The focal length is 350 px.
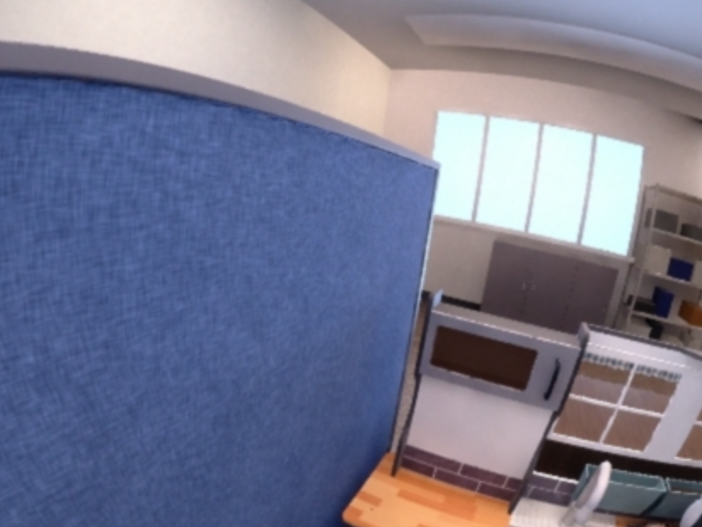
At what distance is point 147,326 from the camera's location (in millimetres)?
254

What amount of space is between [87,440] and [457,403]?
74.7cm

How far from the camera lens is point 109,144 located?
19.5cm

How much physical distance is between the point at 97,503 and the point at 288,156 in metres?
0.40

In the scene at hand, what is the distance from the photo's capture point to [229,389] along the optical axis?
1.165 feet

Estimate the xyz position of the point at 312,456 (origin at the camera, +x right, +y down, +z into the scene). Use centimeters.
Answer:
(-7.4, 34.4, 56.9)

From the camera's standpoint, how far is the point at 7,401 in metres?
0.14

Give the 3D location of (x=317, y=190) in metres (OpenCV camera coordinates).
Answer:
(-0.042, -0.091, 0.433)

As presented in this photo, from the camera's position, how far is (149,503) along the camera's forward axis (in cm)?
25.8

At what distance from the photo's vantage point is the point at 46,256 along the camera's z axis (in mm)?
170

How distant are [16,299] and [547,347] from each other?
76.2 centimetres

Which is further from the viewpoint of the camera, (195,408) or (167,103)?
(195,408)

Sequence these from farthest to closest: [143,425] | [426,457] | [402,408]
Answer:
1. [402,408]
2. [426,457]
3. [143,425]

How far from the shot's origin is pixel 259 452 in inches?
16.66

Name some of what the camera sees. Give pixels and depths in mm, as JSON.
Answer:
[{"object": "microwave door", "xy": [529, 381], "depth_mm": 631}, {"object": "faucet spout", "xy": [581, 515], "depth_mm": 491}]

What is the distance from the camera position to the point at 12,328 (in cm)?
15.0

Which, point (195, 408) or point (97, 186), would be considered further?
point (195, 408)

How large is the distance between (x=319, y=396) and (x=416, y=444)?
43.7 cm
